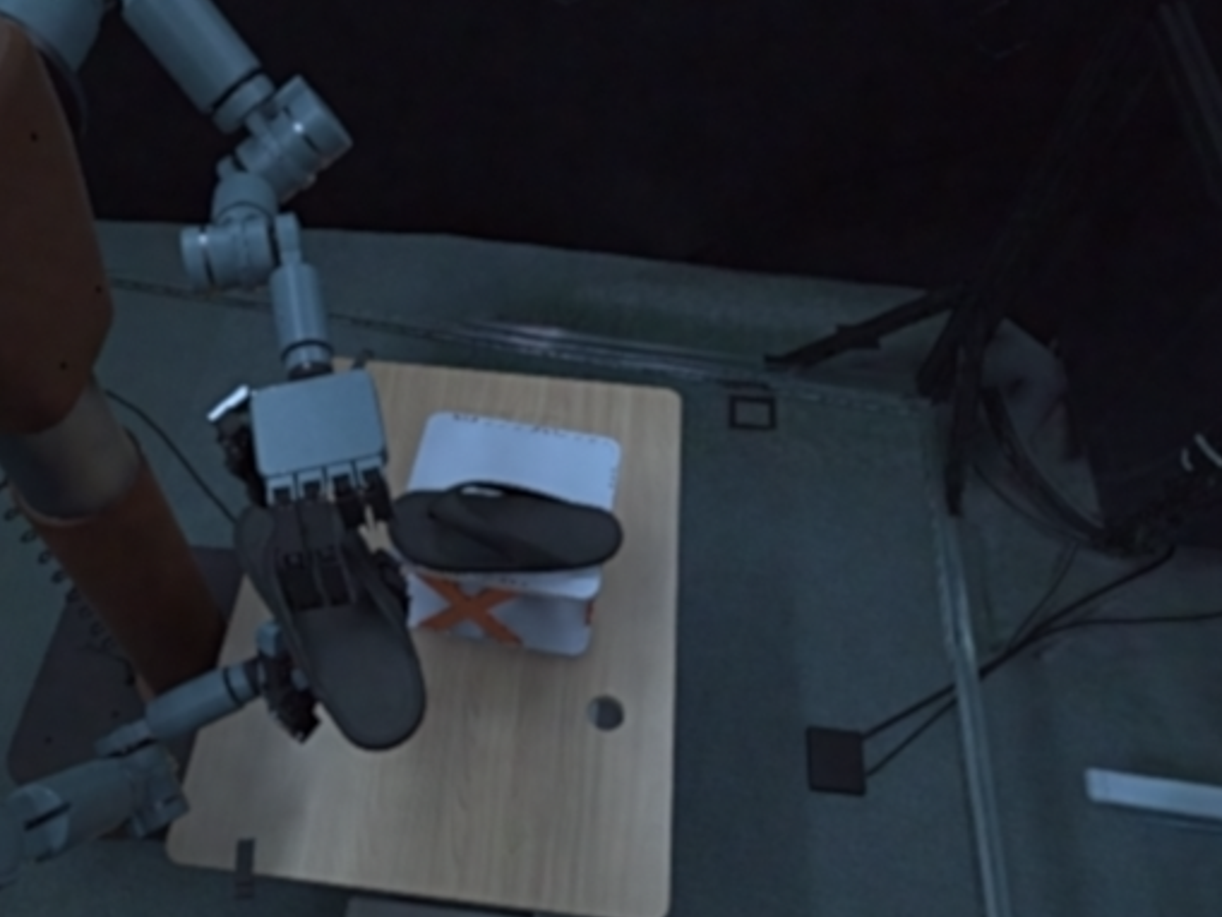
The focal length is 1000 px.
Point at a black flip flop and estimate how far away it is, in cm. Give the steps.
Location: (514, 536)
Edge pixels: (505, 482), (505, 573)
Size in the image = 573 − 482 = 91 px
Actual size ≈ 11.4 cm
Depth = focal length × actual size ÷ size in the image = 1000 × 11.4 ÷ 91 = 125.3 cm
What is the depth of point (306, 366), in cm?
86.9
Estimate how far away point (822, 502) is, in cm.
218.0
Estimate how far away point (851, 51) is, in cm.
202.5
